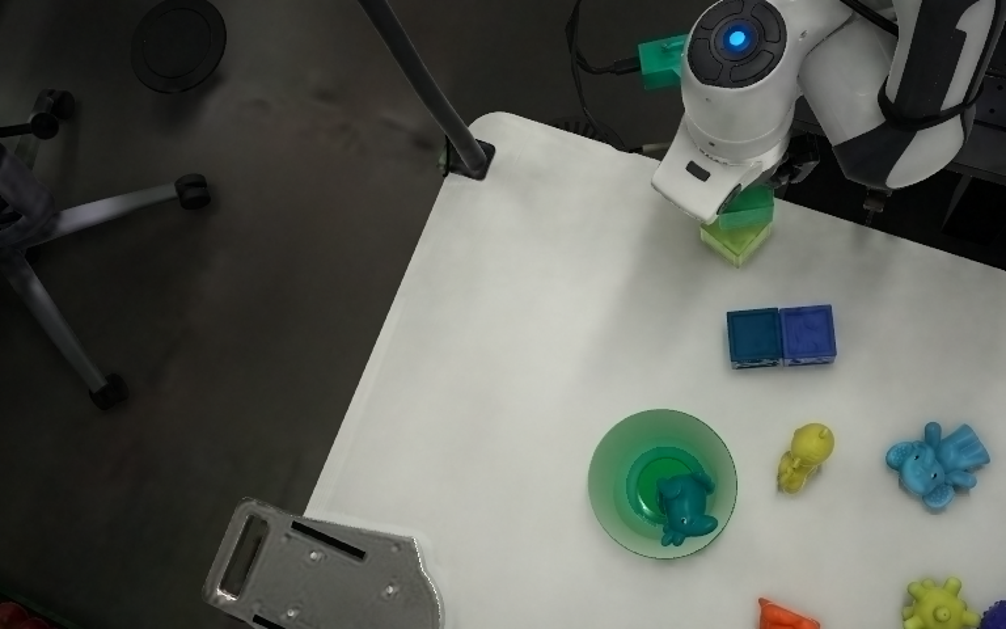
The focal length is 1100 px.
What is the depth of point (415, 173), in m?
2.005
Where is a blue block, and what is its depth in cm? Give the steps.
Pixel: (752, 347)
Opposite edges: (728, 341), (780, 336)
Size in the image = sqrt((780 - 728)^2 + (341 - 336)^2) = 52 px
Actual size ≈ 5.4 cm
Distance from the camera = focal length * actual size / size in the image = 1100 * 5.4 / 52 = 114.2 cm
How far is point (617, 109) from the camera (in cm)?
194.6
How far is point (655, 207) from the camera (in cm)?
126.1
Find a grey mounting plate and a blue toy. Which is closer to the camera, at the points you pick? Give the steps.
Grey mounting plate: at (313, 583), depth ≈ 123.9 cm
Blue toy: at (942, 459), depth ≈ 111.5 cm
Depths: 111.5 < 123.9
Closer: blue toy
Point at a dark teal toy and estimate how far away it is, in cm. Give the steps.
Pixel: (676, 502)
Opposite edges: (683, 474), (691, 536)
Size in the image = sqrt((691 - 683)^2 + (536 - 474)^2) = 63 px
Actual size ≈ 6.6 cm
Distance from the camera = focal length * actual size / size in the image = 1100 * 6.6 / 63 = 115.2 cm
